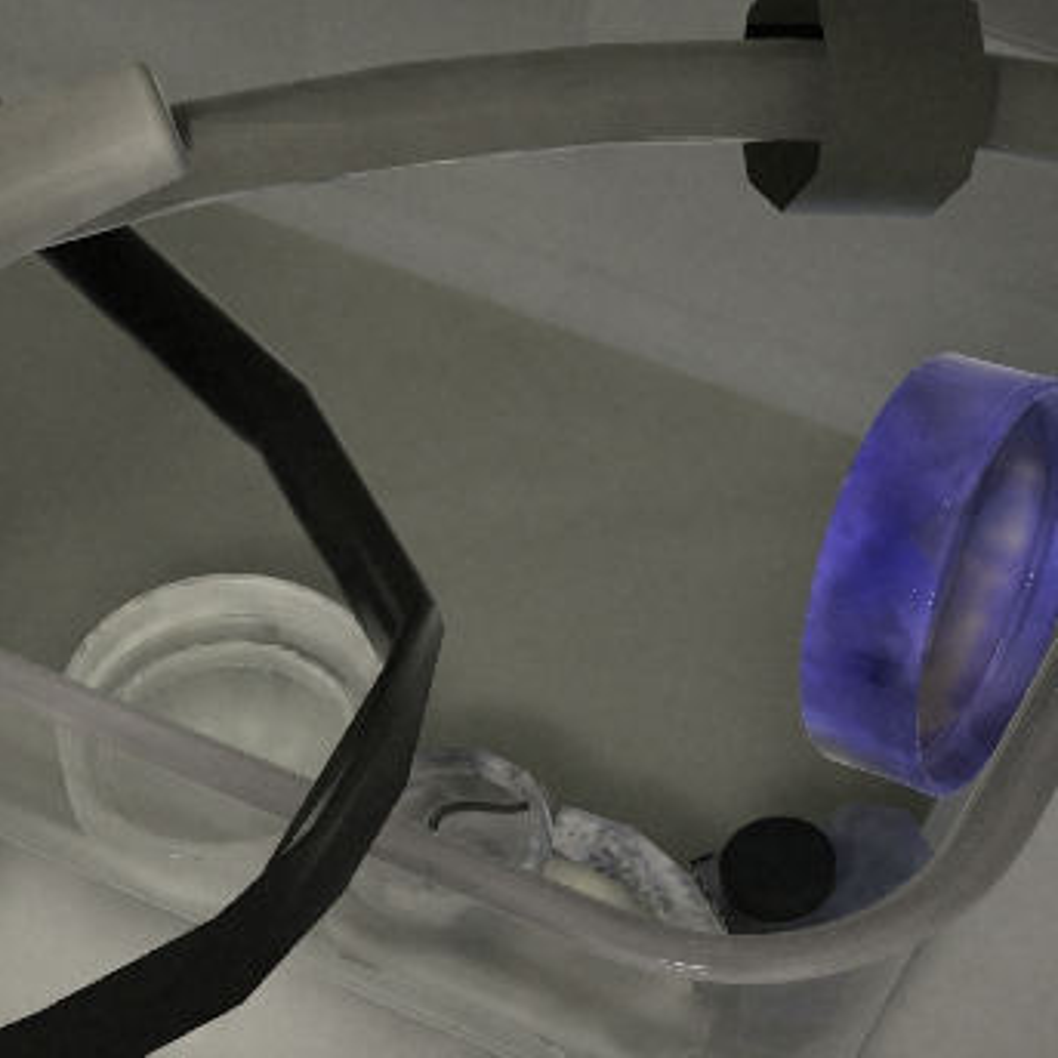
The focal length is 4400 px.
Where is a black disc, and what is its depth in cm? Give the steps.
Pixel: (800, 880)
Endpoints: (718, 871), (838, 871)
Apparent span = 838 - 718 = 120 px
Physical span: about 1.1 cm
Distance from the camera = focal length * physical span / apparent span = 4400 * 1.1 / 120 = 40.3 cm
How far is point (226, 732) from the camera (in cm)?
42.3
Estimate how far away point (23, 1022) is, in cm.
21.4
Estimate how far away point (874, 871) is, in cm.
40.5
